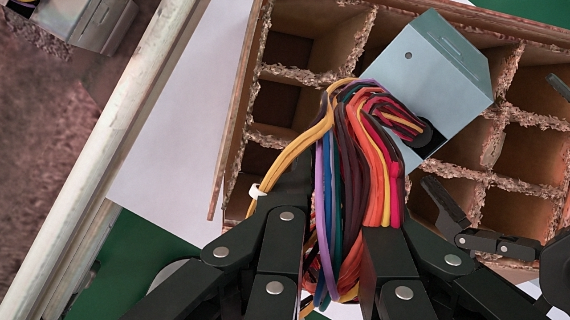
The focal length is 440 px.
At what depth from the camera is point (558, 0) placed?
1.35m

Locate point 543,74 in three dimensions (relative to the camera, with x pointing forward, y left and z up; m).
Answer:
(0.572, -0.335, 0.112)

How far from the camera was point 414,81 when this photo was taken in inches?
9.91

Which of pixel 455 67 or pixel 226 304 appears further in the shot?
pixel 455 67

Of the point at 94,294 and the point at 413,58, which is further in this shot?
the point at 94,294

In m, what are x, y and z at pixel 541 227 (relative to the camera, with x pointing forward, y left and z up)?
(0.531, -0.309, -0.081)

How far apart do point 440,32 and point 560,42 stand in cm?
30.3

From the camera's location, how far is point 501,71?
1.620 feet

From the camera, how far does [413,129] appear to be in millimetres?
251

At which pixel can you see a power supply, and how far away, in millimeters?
(408, 80), 253 millimeters

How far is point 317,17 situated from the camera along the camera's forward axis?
0.54 metres

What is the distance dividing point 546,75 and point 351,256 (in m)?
0.57

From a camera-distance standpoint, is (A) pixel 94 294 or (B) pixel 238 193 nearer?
(B) pixel 238 193

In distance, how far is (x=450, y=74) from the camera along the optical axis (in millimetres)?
243

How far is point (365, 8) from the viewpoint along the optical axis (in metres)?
0.45

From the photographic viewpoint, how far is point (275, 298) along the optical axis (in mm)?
94

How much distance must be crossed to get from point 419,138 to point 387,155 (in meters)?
0.14

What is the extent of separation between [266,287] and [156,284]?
116.9 centimetres
